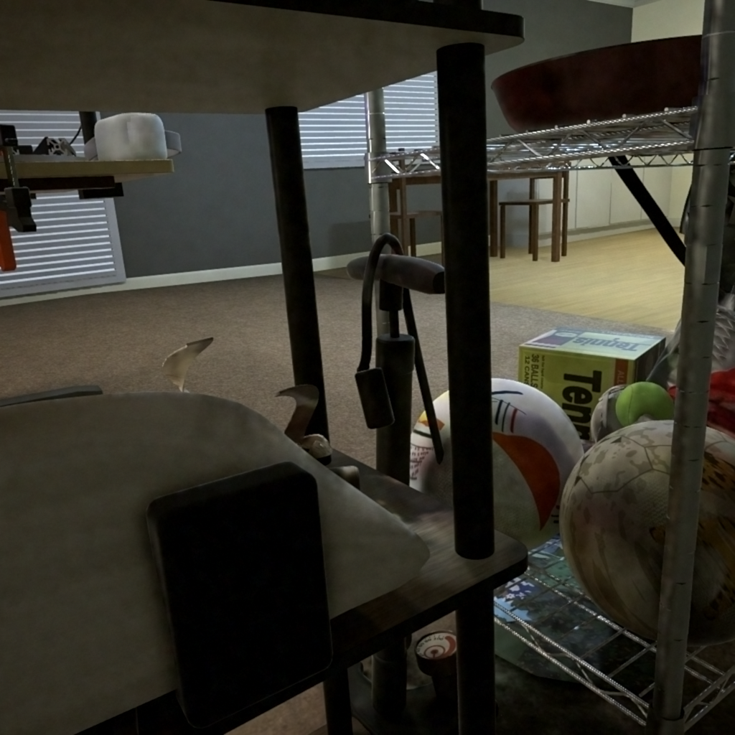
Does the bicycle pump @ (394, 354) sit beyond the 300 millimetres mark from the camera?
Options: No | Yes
Yes
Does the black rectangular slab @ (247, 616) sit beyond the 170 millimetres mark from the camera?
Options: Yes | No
Yes
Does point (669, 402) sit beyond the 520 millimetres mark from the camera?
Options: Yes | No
Yes
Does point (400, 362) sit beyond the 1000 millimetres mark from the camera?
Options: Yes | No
No
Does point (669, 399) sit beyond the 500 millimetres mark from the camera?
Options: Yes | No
Yes
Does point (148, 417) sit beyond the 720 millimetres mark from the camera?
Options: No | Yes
No
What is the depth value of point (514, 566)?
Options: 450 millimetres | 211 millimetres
450 millimetres
